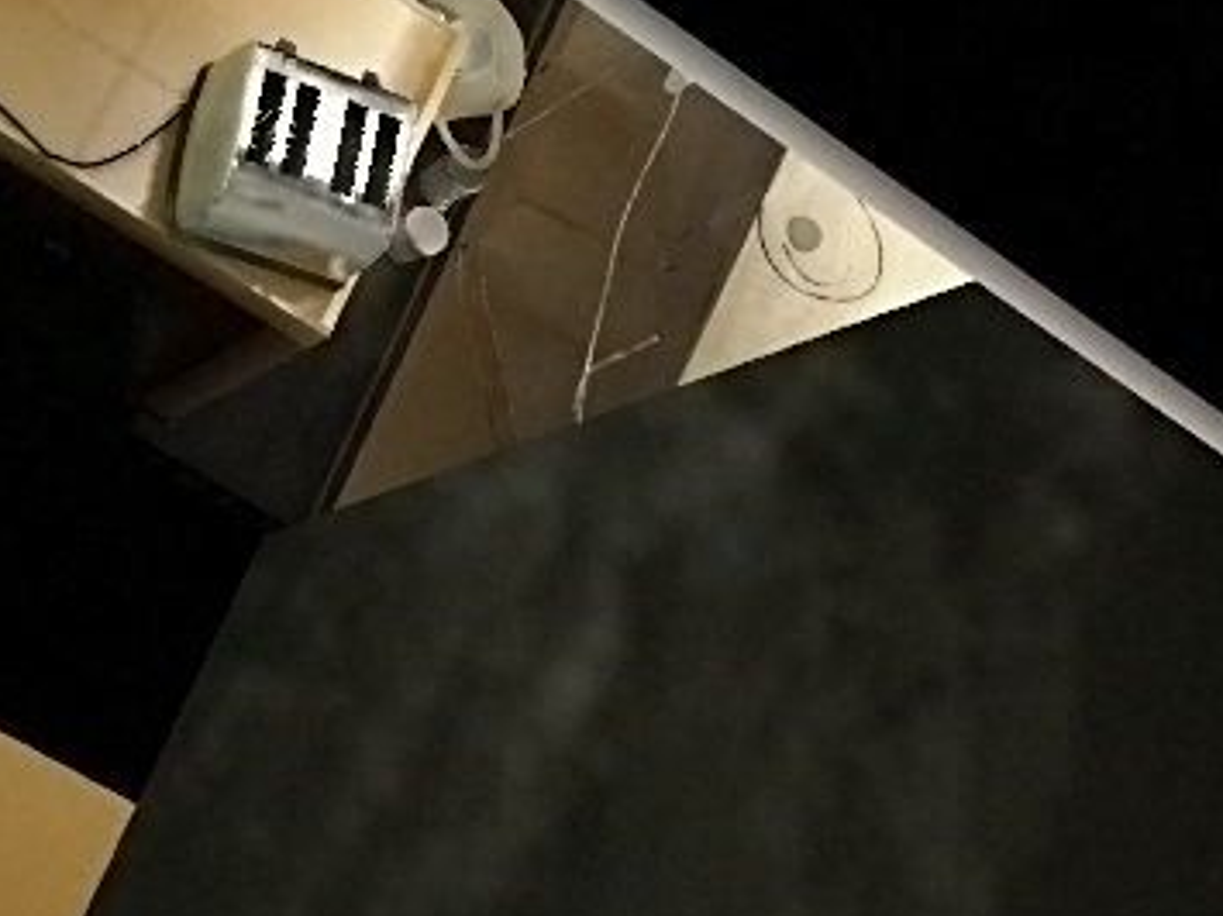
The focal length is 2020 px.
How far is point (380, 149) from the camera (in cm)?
281.0
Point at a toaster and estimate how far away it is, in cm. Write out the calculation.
Position in the image: (263, 115)
Endpoints: (179, 122), (401, 196)
Apparent size = √((401 − 179)² + (196 − 122)²) = 234 px
True size ≈ 32.8 cm
Depth = focal length × true size / apparent size = 2020 × 32.8 / 234 = 283.1 cm
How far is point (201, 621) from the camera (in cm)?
344.9
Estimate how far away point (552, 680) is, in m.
2.296
